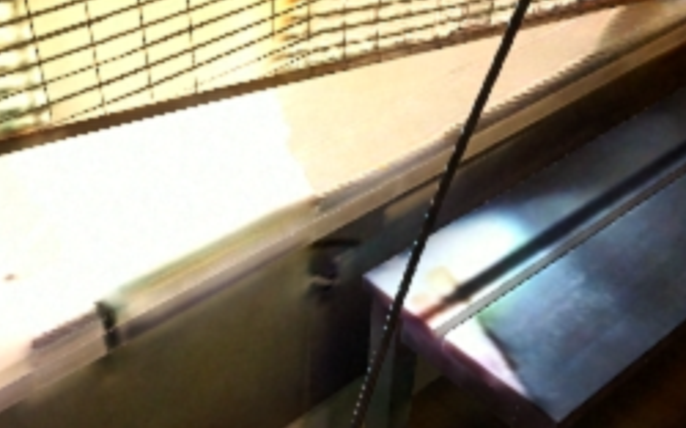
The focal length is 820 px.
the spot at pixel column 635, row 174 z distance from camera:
45.5 inches.
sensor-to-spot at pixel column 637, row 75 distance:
55.5 inches.
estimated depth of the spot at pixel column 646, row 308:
37.3 inches.
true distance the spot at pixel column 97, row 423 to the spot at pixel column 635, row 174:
30.5 inches.
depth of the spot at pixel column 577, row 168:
45.9 inches.
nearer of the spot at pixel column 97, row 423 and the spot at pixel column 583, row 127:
The spot at pixel column 97, row 423.
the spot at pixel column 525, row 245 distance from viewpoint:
40.7 inches.
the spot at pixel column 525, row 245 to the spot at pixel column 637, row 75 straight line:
20.8 inches.
